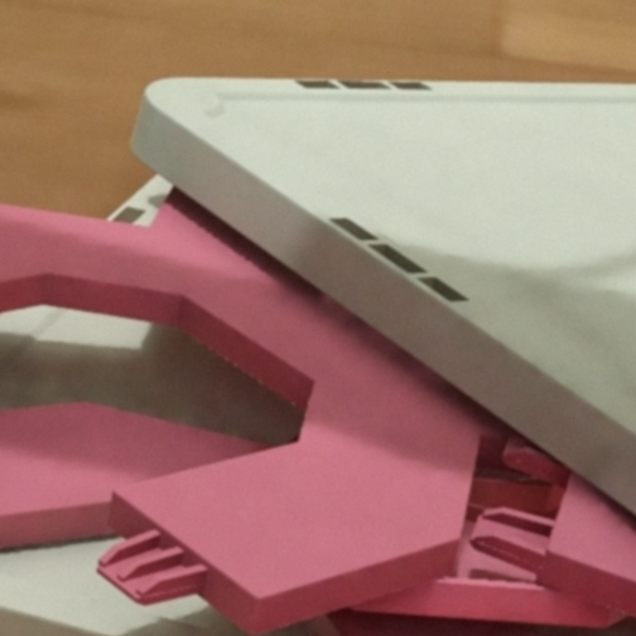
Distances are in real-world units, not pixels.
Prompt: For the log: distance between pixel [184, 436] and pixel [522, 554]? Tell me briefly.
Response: 9.5cm or so.

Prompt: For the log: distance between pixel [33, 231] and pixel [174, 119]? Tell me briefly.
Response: 4.5cm or so.

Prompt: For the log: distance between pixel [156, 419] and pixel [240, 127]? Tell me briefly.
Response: 8.3cm or so.

